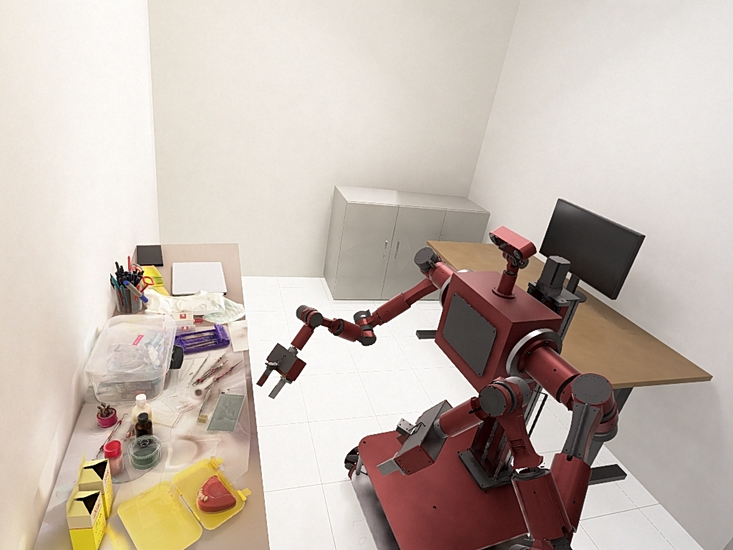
point-to-point distance the yellow case @ column 154, row 519–the rectangular slab @ column 226, row 405 ... 36 centimeters
point-to-point distance point column 177, row 390–point column 570, row 253 ... 210 centimeters
point-to-point distance point column 245, row 412–point column 76, row 444 ... 41 centimeters
point-to-point distance point column 615, row 266–point column 252, row 485 ... 195 centimeters
closest to lens, the rectangular slab @ column 226, row 405 or point column 570, row 253 ... the rectangular slab @ column 226, row 405
